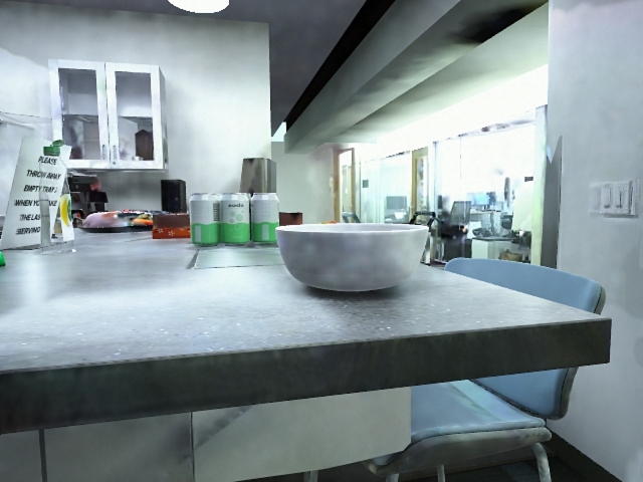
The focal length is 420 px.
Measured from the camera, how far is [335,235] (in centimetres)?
39.3

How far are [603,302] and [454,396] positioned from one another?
38.8cm

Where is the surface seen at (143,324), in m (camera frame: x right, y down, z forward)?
(-0.142, 0.067, 0.332)

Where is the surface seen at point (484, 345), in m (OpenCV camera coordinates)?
(0.122, 0.079, 0.313)

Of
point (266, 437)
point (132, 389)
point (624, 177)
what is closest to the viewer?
point (132, 389)

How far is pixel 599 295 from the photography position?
83.4cm

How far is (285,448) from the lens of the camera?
0.664m

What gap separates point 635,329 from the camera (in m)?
1.425

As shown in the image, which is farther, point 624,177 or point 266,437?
point 624,177

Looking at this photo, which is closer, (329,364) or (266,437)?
(329,364)

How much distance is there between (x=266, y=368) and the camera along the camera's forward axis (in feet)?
0.907

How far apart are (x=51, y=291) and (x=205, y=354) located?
0.302 meters

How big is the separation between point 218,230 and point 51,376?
725 mm

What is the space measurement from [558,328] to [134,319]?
341 millimetres

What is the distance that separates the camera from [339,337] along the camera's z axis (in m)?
0.295

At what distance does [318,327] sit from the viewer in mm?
319

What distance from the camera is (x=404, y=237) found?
0.405 m
